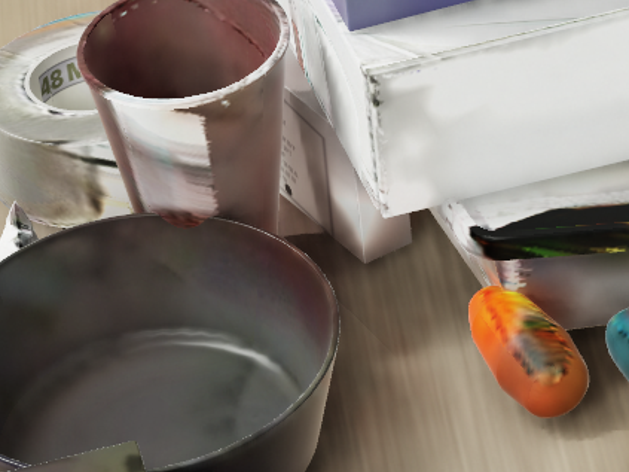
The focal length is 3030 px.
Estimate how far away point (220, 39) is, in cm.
134.9
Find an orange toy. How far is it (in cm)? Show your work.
Position in the image: (500, 316)
Edge pixels: (490, 370), (563, 328)
Span in pixels = sqrt((563 - 490)**2 + (370 - 328)**2) = 84 px
Physical span ~ 3.5 cm
Depth = focal length * physical span / span in pixels = 3030 * 3.5 / 84 = 126.2 cm
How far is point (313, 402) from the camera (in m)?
1.238
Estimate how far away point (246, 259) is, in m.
1.323
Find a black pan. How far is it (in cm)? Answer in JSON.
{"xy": [89, 300], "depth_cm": 134.2}
